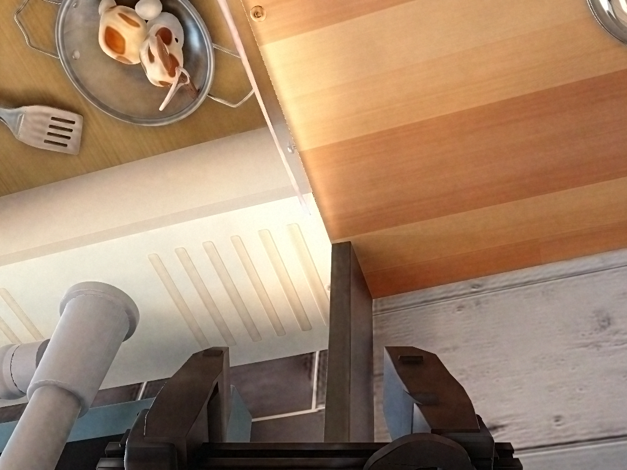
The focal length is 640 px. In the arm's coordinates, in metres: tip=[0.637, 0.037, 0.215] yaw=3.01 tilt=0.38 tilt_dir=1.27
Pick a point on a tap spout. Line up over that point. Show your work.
Tap spout: pixel (56, 407)
Where the gripper would land: (330, 134)
Error right in the image ≈ -0.139 m
Error up in the image ≈ -0.118 m
Image right, in the arm's axes = (cos(yaw), sin(yaw)) = (cos(3.01), sin(3.01)) = (-0.991, 0.131)
Image up, in the arm's axes = (-sin(yaw), cos(yaw)) = (-0.131, -0.991)
Move = error right · image right + error up · image up = -0.139 · (-0.991, 0.131) + (-0.118) · (-0.131, -0.991) = (0.153, 0.099) m
Target = tip + move = (0.637, 0.037) + (0.153, 0.099) = (0.790, 0.136) m
Length of the move = √(0.153² + 0.099²) = 0.182 m
Already lined up (within 0.02 m)? 0.182 ≥ 0.02, so no
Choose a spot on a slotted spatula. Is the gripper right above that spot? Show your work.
Slotted spatula: pixel (37, 125)
Where the gripper would land: (330, 134)
Error right in the image ≈ -0.204 m
Error up in the image ≈ -0.045 m
Image right, in the arm's axes = (cos(yaw), sin(yaw)) = (cos(3.01), sin(3.01)) = (-0.991, 0.131)
Image up, in the arm's axes = (-sin(yaw), cos(yaw)) = (-0.131, -0.991)
Move = error right · image right + error up · image up = -0.204 · (-0.991, 0.131) + (-0.045) · (-0.131, -0.991) = (0.208, 0.018) m
Target = tip + move = (0.637, 0.037) + (0.208, 0.018) = (0.845, 0.055) m
Length of the move = √(0.208² + 0.018²) = 0.209 m
Lined up (within 0.02 m)? 0.209 ≥ 0.02, so no
